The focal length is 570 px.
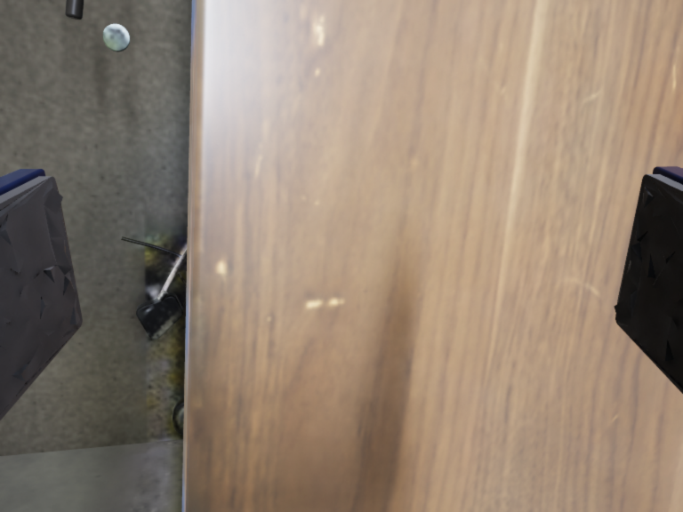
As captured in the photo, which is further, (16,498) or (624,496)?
(16,498)

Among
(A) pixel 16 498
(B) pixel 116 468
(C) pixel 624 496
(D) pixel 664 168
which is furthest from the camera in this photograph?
(B) pixel 116 468

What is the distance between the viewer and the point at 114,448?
3.483 ft

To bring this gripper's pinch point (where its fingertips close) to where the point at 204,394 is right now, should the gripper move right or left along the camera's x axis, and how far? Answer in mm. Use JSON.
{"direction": "left", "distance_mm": 46}

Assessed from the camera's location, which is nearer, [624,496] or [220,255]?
[220,255]

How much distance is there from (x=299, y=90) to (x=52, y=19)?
90.1 cm

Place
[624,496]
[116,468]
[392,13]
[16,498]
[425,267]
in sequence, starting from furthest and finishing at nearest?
1. [116,468]
2. [16,498]
3. [624,496]
4. [425,267]
5. [392,13]

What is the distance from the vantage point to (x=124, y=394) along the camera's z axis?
105.5 cm

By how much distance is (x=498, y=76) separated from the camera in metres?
0.193

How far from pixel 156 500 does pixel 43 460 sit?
243mm

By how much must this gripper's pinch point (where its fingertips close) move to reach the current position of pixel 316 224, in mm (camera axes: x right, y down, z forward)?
(-9, -9, 94)

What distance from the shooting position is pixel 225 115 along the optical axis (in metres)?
0.170

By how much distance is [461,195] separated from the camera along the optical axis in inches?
7.80

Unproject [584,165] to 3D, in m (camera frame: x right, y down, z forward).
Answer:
(0.089, -0.033, 0.210)

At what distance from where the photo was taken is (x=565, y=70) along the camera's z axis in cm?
19.9

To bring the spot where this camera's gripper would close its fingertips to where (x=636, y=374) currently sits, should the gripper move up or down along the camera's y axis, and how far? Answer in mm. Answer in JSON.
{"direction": "down", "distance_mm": 50}

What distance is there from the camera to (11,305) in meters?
0.073

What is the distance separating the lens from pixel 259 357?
18.9cm

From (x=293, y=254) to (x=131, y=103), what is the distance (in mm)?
875

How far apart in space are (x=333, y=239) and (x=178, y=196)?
0.873m

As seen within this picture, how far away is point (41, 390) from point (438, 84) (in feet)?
3.405

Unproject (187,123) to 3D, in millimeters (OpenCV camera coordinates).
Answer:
(-265, -228, 986)

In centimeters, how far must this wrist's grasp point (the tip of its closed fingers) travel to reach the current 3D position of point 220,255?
9.5

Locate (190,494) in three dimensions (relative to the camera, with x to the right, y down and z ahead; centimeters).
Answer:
(-5.1, 8.0, 19.3)

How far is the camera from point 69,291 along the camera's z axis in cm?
9.0

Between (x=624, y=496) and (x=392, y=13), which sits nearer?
(x=392, y=13)

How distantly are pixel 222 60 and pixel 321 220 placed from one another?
0.056m
